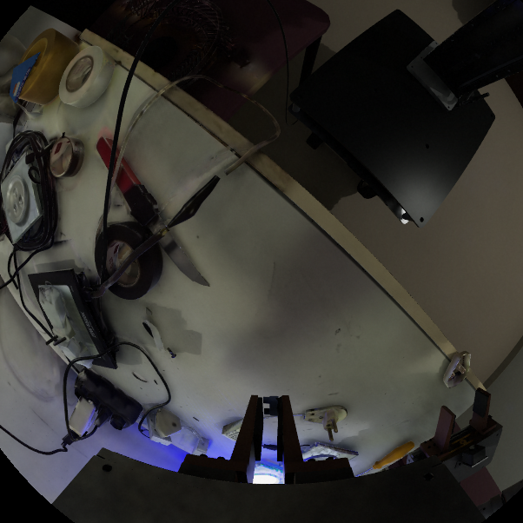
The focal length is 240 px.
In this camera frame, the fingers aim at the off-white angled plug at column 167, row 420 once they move down.
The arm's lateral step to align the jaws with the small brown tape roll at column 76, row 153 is 185 millimeters left.
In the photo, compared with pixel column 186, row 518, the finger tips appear higher.
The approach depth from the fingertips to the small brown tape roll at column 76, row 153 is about 26 millimeters.
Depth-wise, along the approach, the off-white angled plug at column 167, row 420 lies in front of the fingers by 86 millimeters.
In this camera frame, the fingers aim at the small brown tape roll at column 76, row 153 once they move up.
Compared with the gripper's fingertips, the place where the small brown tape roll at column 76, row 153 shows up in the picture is higher.
